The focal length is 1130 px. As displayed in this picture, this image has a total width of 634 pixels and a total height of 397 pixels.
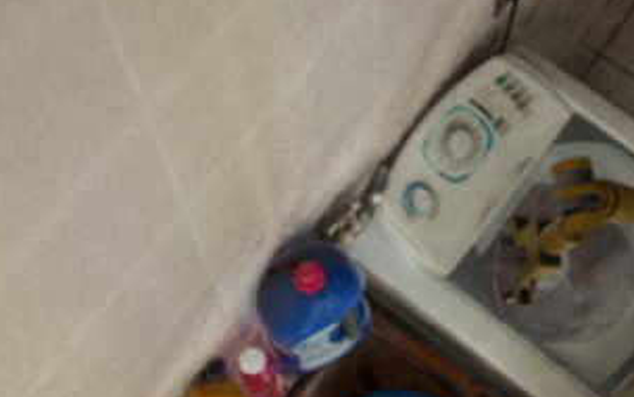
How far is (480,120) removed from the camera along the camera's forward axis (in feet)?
7.244

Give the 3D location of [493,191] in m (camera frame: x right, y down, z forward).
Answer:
(0.343, -0.014, 2.192)

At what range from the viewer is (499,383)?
85.92 inches

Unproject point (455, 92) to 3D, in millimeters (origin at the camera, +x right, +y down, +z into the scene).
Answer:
(272, -206, 2202)

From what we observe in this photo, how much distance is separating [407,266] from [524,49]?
21.13 inches

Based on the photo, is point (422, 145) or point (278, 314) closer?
point (278, 314)

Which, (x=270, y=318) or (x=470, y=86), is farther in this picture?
(x=470, y=86)

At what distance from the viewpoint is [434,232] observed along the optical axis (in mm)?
2146

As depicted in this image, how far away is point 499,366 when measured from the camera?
6.881ft

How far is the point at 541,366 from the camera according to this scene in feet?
6.856

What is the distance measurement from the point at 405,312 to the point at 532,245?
42.3cm

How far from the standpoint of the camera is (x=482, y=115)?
7.251 feet

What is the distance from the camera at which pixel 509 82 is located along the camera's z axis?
223.0 centimetres

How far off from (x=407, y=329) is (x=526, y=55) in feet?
2.006

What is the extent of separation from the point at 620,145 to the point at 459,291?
45.2cm

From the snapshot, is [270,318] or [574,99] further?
[574,99]

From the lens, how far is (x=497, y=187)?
219.5 centimetres
